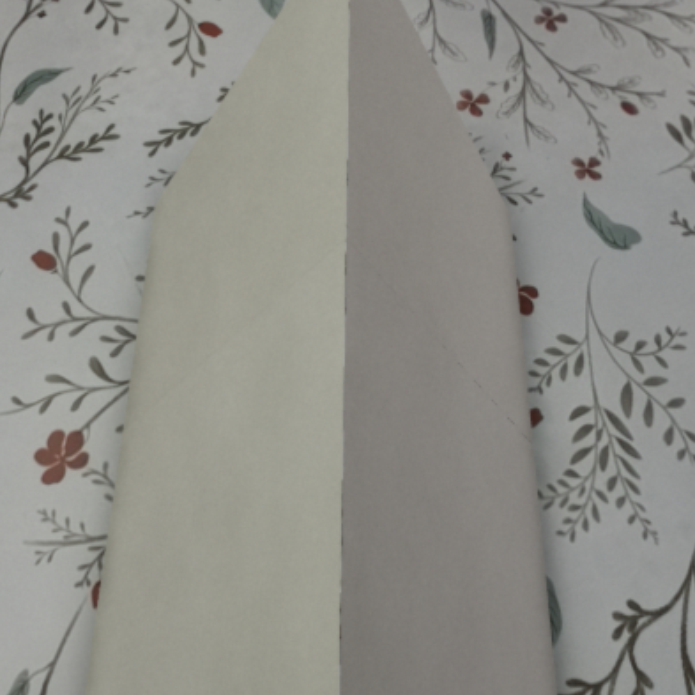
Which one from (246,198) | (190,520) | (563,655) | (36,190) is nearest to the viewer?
(190,520)

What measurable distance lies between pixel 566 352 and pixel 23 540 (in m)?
0.193

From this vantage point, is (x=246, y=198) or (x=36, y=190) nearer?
(x=246, y=198)

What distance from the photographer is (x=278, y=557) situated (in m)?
0.111

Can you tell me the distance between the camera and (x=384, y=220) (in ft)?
0.465

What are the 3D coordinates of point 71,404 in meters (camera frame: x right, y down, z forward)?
(-0.095, 0.020, 0.220)

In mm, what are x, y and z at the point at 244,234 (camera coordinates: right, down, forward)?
(-26, -28, 167)

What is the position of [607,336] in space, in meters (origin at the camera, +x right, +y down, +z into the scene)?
(0.092, -0.003, 0.245)

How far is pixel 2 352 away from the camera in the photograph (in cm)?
22.7

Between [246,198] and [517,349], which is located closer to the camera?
[246,198]

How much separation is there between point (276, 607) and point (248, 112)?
13.7cm

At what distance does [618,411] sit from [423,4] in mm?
204

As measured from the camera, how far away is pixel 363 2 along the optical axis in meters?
0.159

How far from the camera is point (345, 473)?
103 mm

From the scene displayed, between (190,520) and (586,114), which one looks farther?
(586,114)

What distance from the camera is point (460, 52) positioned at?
305 millimetres

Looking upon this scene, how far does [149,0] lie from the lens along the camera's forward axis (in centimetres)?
31.1

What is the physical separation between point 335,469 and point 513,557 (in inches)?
3.69

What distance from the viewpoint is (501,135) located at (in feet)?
0.935

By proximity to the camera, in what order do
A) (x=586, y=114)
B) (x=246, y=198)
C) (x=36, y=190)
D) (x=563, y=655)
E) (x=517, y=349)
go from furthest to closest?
(x=586, y=114)
(x=36, y=190)
(x=517, y=349)
(x=563, y=655)
(x=246, y=198)

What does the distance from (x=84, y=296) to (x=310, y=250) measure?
13.9 centimetres

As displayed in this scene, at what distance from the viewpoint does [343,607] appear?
0.307 feet

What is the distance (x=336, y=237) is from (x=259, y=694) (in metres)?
0.081
